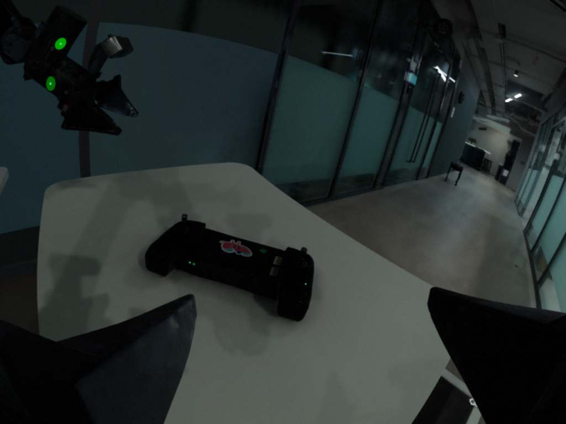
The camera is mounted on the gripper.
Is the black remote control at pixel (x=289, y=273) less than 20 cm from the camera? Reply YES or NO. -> NO
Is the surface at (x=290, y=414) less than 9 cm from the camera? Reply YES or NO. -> NO
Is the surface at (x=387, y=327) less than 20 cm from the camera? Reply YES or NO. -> NO
